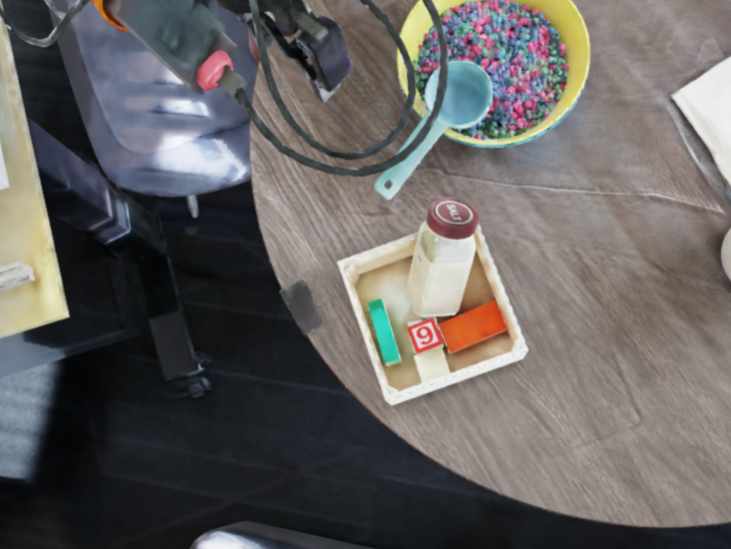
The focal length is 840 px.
Question: What's the distance from my viewpoint to the green block seen at <392, 358>?
Answer: About 75.7 cm

Question: What is the depth value of the spice jar seen at <436, 274>?
Answer: About 72.6 cm

Question: From the camera, how far is the spot at pixel <726, 405>?
Answer: About 75.2 cm

Question: What's the range from the camera to the spot at pixel <225, 112>?
Answer: About 158.6 cm

Question: Give an estimate of the distance between the green block seen at <392, 358> and the spice jar seen at <436, 274>.
Answer: About 9.0 cm

Question: how far between the spot at pixel <507, 22> and the spot at pixel <225, 112>
Answer: About 88.4 cm

Question: If I'm looking through this camera, how far away is the spot at pixel <523, 230>?
Answer: About 80.6 cm

